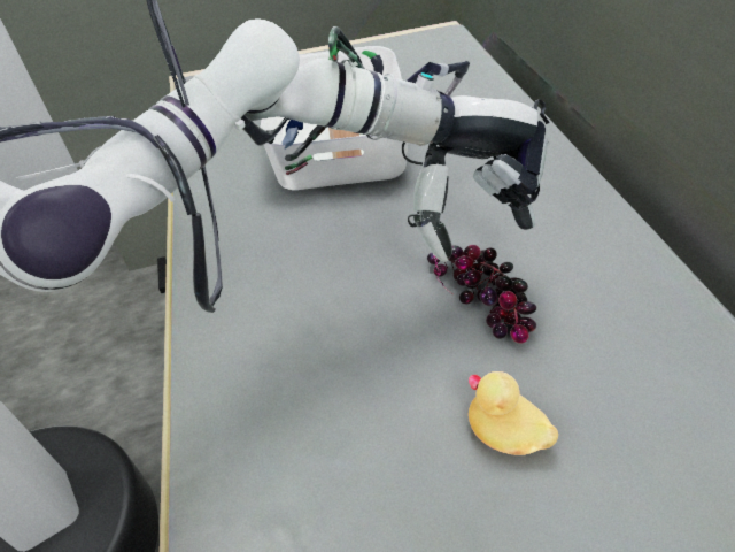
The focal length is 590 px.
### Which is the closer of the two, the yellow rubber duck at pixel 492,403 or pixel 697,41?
yellow rubber duck at pixel 492,403

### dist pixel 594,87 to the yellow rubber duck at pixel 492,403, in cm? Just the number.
79.3

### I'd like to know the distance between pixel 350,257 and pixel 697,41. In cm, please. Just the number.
57.8

